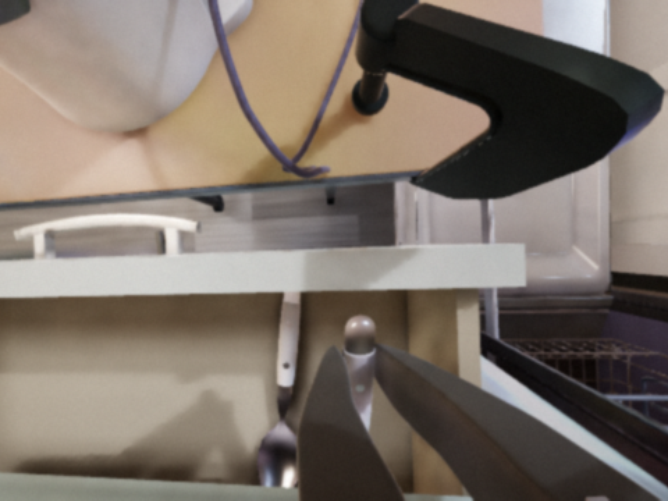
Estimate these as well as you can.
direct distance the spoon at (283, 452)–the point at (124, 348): 0.160 m
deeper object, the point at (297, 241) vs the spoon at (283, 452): The point at (297, 241)
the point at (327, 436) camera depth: 0.076 m
